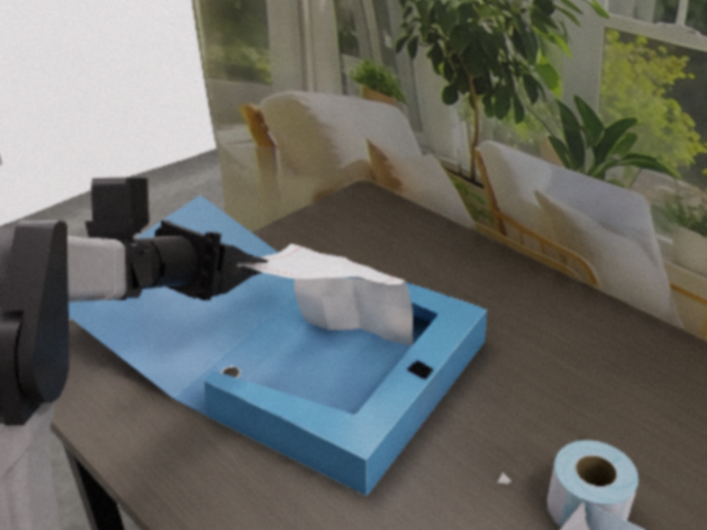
Give me the direct distance from the white document sheet at 376,311 to the spot at pixel 376,189. Use cm.
=> about 45.1 cm
checking depth order, the white document sheet at 376,311 or the light blue label roll at 606,518 nearer the camera?
=> the light blue label roll
What distance separates the spot at pixel 643,357 from the camera (cm)?
=> about 104.7 cm
Camera-to-spot at pixel 531,376 range (cm)?
=> about 102.0 cm
Now determine: the spot at pixel 624,341 or the spot at pixel 371,438, which is farther from the camera?
=> the spot at pixel 624,341
distance from camera to the spot at pixel 316,515 (cm)?
=> about 84.1 cm
How far apart, point to point, are the light blue label roll at 606,518 and the spot at pixel 624,341 (cm)?
=> about 36.6 cm
Tell me the distance from the viewpoint to the spot at pixel 338,361. Use cm.
=> about 104.8 cm
